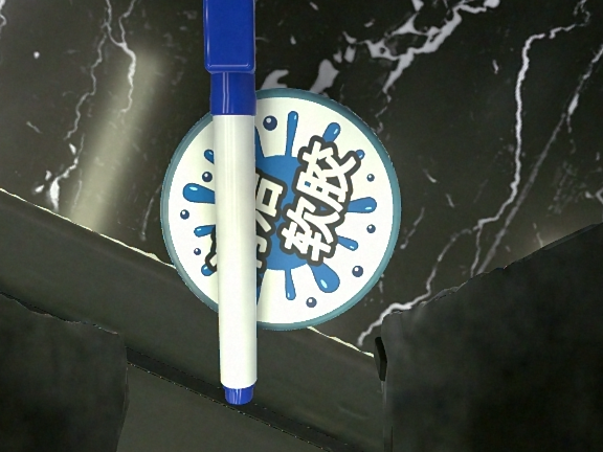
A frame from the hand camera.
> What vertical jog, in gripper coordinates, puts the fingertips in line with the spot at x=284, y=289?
down 3.1 cm
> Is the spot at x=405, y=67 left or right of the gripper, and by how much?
right 5.2 cm
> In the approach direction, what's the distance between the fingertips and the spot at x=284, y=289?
5.8 cm
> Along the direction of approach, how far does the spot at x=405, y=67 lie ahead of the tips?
14.5 cm
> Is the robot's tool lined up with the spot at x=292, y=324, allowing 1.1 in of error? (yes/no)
no
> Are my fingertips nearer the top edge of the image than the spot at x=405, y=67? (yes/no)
no
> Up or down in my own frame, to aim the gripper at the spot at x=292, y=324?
down
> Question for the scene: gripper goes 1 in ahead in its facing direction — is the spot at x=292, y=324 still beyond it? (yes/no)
yes
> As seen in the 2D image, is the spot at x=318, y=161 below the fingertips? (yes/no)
no
